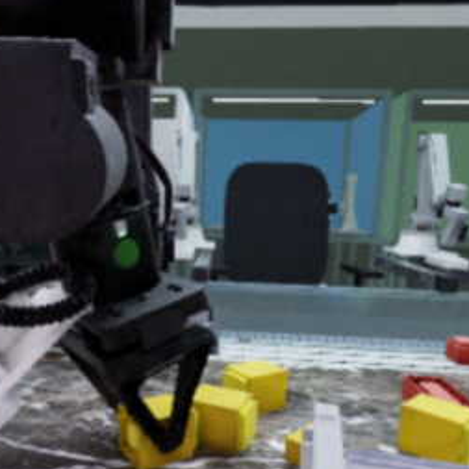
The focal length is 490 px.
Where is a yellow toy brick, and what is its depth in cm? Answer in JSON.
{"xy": [238, 418], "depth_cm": 31.4}
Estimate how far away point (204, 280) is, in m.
0.999
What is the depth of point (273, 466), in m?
0.305
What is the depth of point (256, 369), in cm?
38.9
